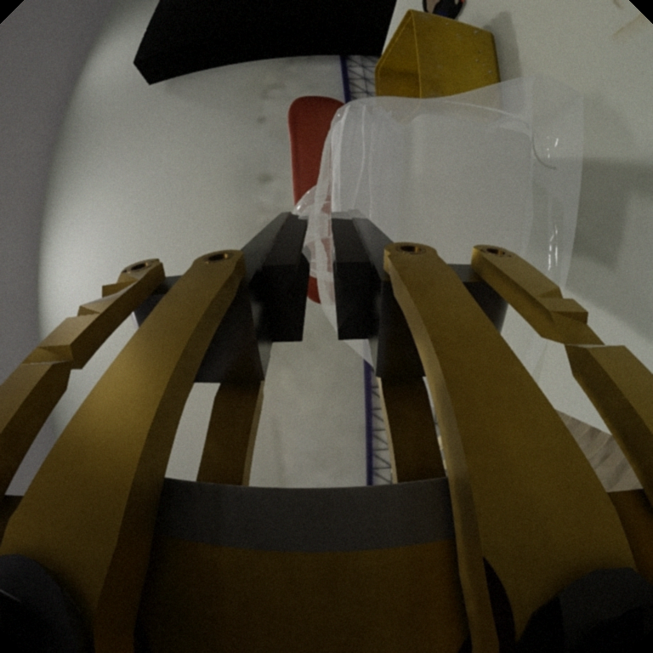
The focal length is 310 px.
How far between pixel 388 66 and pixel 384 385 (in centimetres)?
50.2

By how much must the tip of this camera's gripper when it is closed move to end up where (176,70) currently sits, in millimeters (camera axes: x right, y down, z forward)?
(-862, -1433, 1053)

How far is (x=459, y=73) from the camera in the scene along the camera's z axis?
21.4 cm

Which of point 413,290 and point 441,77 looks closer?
point 413,290

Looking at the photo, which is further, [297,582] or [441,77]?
[441,77]

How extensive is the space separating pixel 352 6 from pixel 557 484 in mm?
2050

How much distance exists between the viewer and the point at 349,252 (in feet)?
0.233

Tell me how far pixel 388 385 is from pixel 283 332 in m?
0.028

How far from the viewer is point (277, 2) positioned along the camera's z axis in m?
1.006

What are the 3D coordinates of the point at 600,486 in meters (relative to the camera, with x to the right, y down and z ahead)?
(0.018, 0.011, 0.012)

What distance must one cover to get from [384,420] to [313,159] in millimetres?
804

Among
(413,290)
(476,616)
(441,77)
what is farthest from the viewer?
(441,77)

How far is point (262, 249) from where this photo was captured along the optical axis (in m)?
0.074

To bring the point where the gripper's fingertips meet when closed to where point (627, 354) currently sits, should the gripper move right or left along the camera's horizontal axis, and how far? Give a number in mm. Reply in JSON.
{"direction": "right", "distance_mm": 37}

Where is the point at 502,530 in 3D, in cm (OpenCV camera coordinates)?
(1.0, 1.1, 1.2)

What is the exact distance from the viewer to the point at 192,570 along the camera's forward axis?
0.56 inches

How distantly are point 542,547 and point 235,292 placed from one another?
0.163 ft

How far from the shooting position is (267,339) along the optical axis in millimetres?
69

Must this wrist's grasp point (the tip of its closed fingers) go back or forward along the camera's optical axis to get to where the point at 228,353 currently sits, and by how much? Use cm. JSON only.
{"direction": "back", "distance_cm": 6.6}

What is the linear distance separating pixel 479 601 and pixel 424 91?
33.1cm

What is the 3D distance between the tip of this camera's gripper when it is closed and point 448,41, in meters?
0.290

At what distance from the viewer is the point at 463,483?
0.016m

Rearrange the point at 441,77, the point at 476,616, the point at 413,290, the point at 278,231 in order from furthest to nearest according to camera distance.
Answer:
the point at 441,77 → the point at 278,231 → the point at 413,290 → the point at 476,616

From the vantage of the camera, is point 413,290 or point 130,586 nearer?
point 130,586

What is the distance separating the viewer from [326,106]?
735mm

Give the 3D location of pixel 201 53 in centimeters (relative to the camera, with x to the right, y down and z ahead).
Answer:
(-67.7, -148.2, 110.0)

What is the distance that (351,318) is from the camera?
0.237ft
